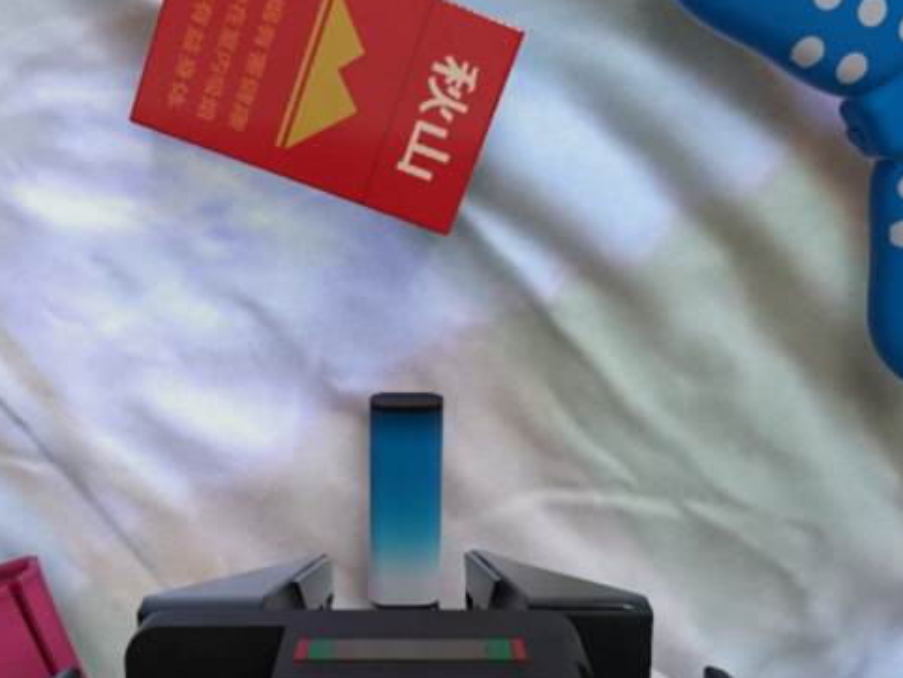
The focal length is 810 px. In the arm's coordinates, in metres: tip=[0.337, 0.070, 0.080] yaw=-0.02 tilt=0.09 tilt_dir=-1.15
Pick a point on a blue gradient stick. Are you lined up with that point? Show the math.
Blue gradient stick: at (408, 528)
Spot straight below the gripper: (399, 519)
Error right in the picture ~ 0.002 m
Error up in the picture ~ -0.003 m
Picture right, in the arm's axes = (cos(yaw), sin(yaw)) = (cos(-0.02), sin(-0.02)) = (1.000, -0.020)
Picture up, in the arm's axes = (-sin(yaw), cos(yaw)) = (0.020, 1.000)
Move = error right * picture right + error up * picture up = 0.002 * (1.000, -0.020) + (-0.003) * (0.020, 1.000) = (0.002, -0.003) m
Target = tip + move = (0.337, 0.070) + (0.002, -0.003) = (0.339, 0.067) m
Length of the move = sqrt(0.002**2 + (-0.003)**2) = 0.004 m
Lined up (within 0.02 m)? 0.004 < 0.02, so yes
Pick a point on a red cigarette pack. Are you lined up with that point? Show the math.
Red cigarette pack: at (246, 62)
Spot straight below the gripper: (399, 519)
Error right in the picture ~ -0.039 m
Error up in the picture ~ 0.130 m
Picture right, in the arm's axes = (cos(yaw), sin(yaw)) = (cos(-0.02), sin(-0.02)) = (1.000, -0.020)
Picture up, in the arm's axes = (-sin(yaw), cos(yaw)) = (0.020, 1.000)
Move = error right * picture right + error up * picture up = -0.039 * (1.000, -0.020) + 0.130 * (0.020, 1.000) = (-0.036, 0.131) m
Target = tip + move = (0.337, 0.070) + (-0.036, 0.131) = (0.301, 0.201) m
Length of the move = sqrt((-0.036)**2 + 0.131**2) = 0.136 m
Lined up (within 0.02 m)? 0.136 >= 0.02, so no
